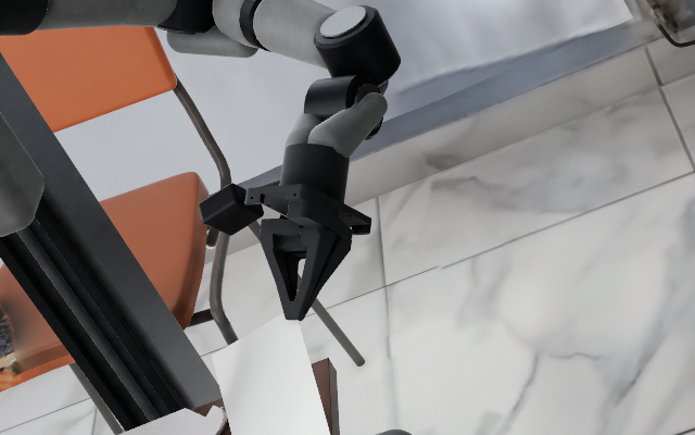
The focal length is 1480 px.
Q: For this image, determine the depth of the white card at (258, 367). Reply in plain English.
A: In this image, the depth of the white card at (258, 367) is roughly 1.25 m.
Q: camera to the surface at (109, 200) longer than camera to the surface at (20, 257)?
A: yes
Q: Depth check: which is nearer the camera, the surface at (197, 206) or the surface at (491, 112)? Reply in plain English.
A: In this photo, of the surface at (197, 206) and the surface at (491, 112), the one closer to the camera is the surface at (197, 206).
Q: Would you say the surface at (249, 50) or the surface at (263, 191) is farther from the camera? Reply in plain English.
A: Of the surface at (249, 50) and the surface at (263, 191), the more distant from the viewpoint is the surface at (249, 50).
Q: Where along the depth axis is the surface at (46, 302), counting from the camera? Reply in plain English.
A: From the lens, the surface at (46, 302) is about 1.78 m away.
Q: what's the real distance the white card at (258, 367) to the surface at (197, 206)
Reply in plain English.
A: The distance from the white card at (258, 367) to the surface at (197, 206) is 1.06 m.
